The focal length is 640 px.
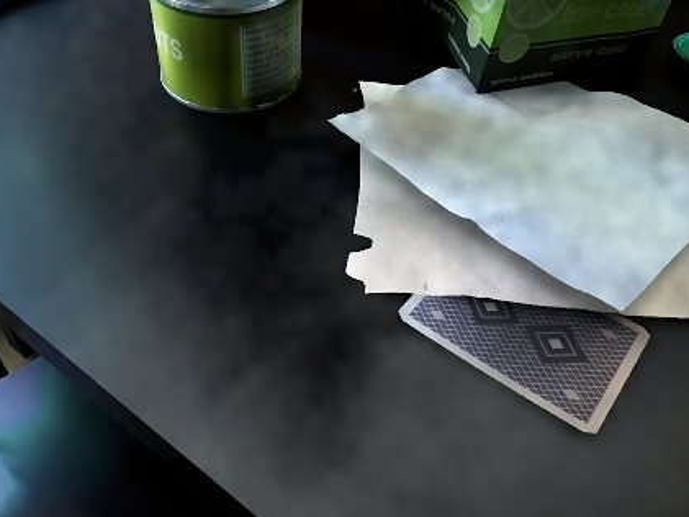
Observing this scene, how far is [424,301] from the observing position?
10.96 inches

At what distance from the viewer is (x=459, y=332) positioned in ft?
0.883

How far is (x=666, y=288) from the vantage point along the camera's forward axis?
0.293 m

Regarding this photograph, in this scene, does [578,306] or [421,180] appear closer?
[578,306]

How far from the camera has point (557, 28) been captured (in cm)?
37.8

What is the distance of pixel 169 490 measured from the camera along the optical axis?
0.510 meters

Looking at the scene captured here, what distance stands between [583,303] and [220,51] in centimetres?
21.8

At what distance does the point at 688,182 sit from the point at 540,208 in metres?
0.088

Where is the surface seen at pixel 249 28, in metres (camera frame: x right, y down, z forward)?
(-0.049, -0.118, 0.330)

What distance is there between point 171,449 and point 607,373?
0.172 m

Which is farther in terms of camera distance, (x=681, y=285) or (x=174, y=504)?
(x=174, y=504)

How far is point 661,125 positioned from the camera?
0.372 meters

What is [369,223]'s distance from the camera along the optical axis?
1.016 feet

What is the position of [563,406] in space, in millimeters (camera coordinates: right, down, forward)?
(83, 57, 249)

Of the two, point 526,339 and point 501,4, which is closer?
point 526,339

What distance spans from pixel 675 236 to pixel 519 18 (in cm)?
14.6

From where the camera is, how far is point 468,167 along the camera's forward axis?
327 millimetres
